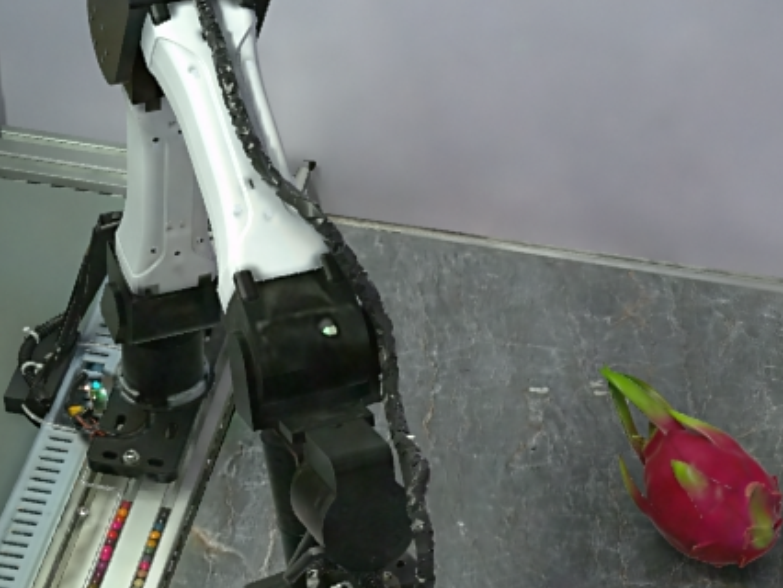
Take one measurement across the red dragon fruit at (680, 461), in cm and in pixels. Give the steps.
Real span: about 8.1 cm
Opposite edges: (639, 509), (712, 426)
Span in pixels = sqrt((712 - 639)^2 + (509 - 426)^2) = 111 px
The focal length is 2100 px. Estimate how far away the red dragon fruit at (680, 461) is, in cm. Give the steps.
Depth = focal length * real span / span in pixels = 2100 * 8.1 / 111 = 153.2 cm
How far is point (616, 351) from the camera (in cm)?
171.3
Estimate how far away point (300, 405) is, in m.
1.22
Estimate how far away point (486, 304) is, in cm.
174.5
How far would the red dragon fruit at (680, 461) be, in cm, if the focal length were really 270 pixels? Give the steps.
Depth = focal length * real span / span in pixels = 270 * 8.1 / 111 = 19.7 cm
